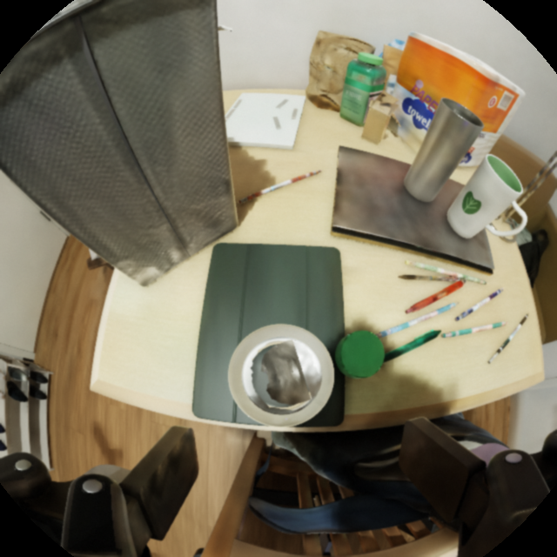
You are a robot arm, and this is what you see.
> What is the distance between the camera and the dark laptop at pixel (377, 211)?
The camera is 0.369 metres from the dark laptop at pixel (377, 211).
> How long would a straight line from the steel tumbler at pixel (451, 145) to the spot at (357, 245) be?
Looks like 0.231 metres.
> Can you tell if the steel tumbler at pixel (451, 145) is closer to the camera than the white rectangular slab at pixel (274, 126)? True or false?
true
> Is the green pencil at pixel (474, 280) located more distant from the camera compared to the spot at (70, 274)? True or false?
false
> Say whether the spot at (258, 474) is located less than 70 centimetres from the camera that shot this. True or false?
true
